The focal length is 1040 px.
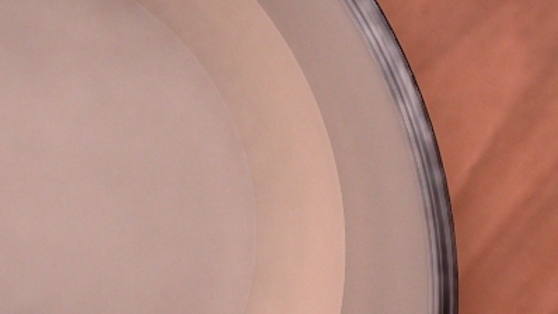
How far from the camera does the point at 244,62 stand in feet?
0.483

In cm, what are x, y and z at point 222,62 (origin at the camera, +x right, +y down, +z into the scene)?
(-0.8, -1.4, 14.9)

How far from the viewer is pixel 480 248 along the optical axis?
0.518ft

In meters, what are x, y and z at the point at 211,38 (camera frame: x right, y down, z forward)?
(-0.010, -0.017, 0.148)

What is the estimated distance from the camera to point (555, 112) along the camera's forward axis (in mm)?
156

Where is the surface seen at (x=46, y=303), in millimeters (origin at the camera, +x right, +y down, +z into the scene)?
(-34, 22, 153)

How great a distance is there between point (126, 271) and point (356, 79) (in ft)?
0.188

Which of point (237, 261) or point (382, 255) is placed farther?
point (237, 261)

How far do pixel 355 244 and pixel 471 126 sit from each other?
0.112 feet

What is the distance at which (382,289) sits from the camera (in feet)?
0.399

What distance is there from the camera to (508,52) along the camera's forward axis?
0.509ft

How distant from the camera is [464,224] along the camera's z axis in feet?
0.516

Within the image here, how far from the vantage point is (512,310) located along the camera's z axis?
15.9 cm

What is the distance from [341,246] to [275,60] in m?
0.027

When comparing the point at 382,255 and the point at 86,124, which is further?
the point at 86,124

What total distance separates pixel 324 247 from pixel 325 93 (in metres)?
0.026

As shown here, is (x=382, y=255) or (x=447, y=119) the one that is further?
(x=447, y=119)

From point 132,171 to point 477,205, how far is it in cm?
5.2

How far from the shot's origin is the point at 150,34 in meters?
0.150

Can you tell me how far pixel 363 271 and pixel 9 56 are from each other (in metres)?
0.061

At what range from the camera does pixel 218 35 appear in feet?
0.484
